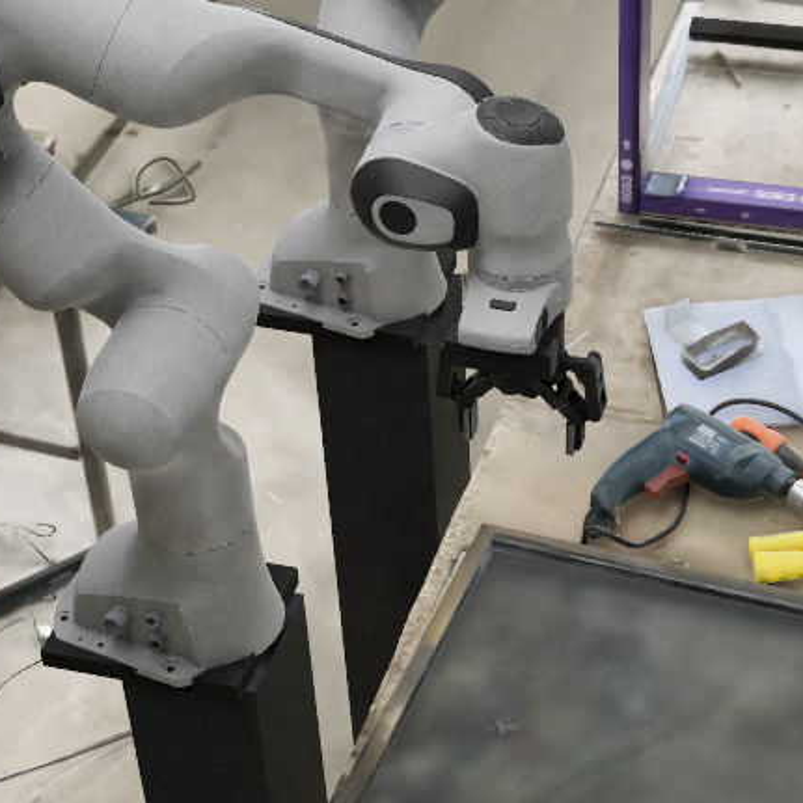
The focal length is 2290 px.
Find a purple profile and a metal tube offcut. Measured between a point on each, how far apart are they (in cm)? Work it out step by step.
Purple profile: pixel (680, 194), depth ≈ 279.5 cm
Metal tube offcut: pixel (723, 334), depth ≈ 260.6 cm
Offset across the image ≈ 18.6 cm
Depth offset = 279.5 - 260.6 = 18.9 cm
Distance = sqrt(offset across the image^2 + depth offset^2) = sqrt(18.6^2 + 18.9^2) = 26.5 cm
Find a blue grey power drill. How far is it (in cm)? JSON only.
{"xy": [736, 477], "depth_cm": 239.4}
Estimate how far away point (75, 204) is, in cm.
195.8
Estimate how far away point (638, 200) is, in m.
2.81
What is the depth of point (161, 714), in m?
2.27
